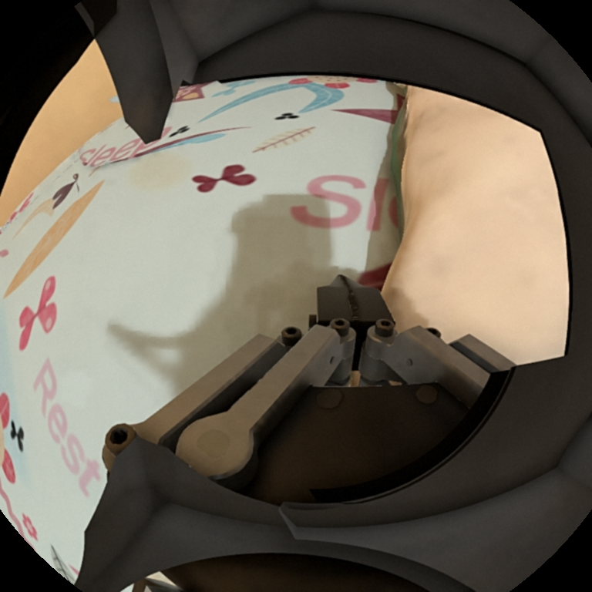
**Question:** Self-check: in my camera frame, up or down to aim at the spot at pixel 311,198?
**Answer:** up

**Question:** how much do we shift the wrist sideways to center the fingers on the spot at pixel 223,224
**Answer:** left by 8.8 centimeters

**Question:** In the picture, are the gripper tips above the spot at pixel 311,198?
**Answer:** no

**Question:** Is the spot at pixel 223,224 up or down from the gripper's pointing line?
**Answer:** up

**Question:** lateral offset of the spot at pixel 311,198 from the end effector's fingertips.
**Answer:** left by 1.7 centimeters

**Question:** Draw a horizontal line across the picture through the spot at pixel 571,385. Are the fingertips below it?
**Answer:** no

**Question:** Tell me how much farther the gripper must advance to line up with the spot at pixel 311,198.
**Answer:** 8.7 centimeters

